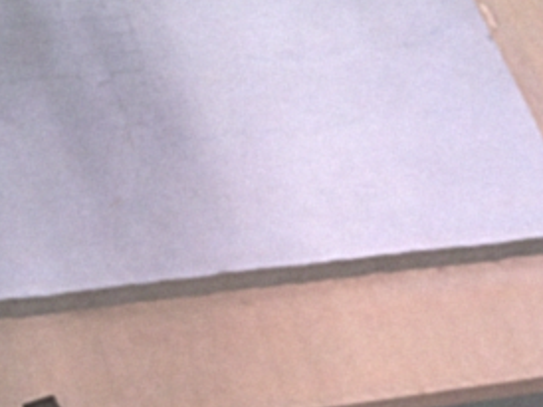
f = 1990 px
(1) What is the distance between the camera and the spot at (165, 10), in m?
Solution: 1.44
(2) What distance separates the spot at (393, 227) from the camera, in m?
Solution: 1.32
(3) Find the distance between the spot at (403, 354) and the spot at (16, 32). Use m.
Solution: 0.37
(4) The spot at (26, 272) is how far from the spot at (393, 227), in m?
Solution: 0.25
(5) How far from the camera would you say the spot at (16, 32) is, in m?
Solution: 1.41
(6) From the camera, how far is the spot at (78, 344), in m?
Solution: 1.24
(7) What's the camera's distance to the spot at (403, 354), in m?
Solution: 1.26
